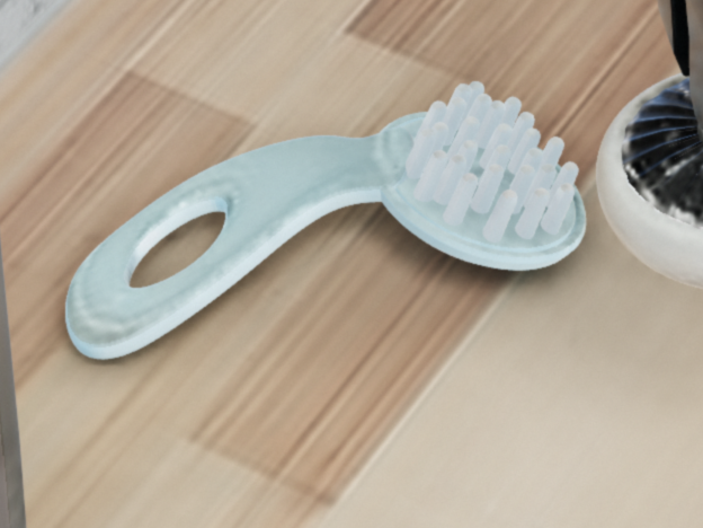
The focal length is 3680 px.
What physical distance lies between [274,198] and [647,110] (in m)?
0.089

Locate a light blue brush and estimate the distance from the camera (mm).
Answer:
(475, 159), 684 mm

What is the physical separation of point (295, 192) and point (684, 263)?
103 millimetres

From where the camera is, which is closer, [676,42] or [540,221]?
[676,42]

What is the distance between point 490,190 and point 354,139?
29 millimetres

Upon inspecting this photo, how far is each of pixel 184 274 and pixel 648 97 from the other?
0.324ft

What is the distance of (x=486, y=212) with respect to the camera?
67.2 cm

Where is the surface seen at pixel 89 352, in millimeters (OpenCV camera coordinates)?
(-47, 16, 663)

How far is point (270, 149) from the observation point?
26.93 inches

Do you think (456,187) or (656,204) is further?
(456,187)

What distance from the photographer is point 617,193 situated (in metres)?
0.604

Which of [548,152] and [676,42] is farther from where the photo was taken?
[548,152]

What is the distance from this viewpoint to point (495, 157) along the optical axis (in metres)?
0.673

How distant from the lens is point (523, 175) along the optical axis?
67.0 centimetres

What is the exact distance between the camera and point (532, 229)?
67.0cm

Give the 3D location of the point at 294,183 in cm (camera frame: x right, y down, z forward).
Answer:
(-1.0, -1.5, 67.6)

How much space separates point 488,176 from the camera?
66.8 cm

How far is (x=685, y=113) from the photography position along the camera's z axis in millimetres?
609
